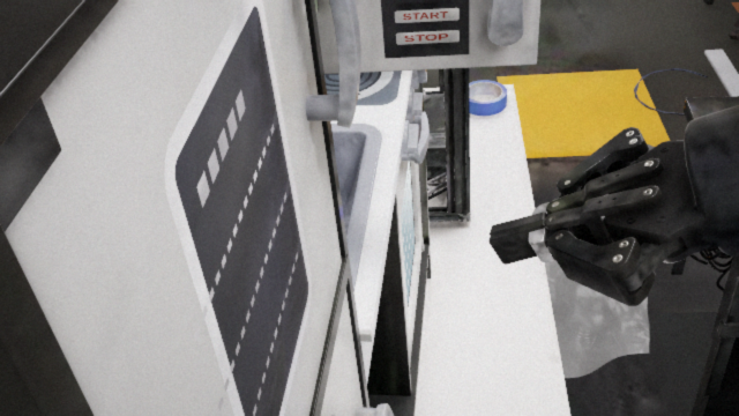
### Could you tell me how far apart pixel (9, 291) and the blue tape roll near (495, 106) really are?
Roughly 5.3 ft

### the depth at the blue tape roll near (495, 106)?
Roughly 5.7 ft

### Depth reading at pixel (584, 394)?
Roughly 7.3 ft

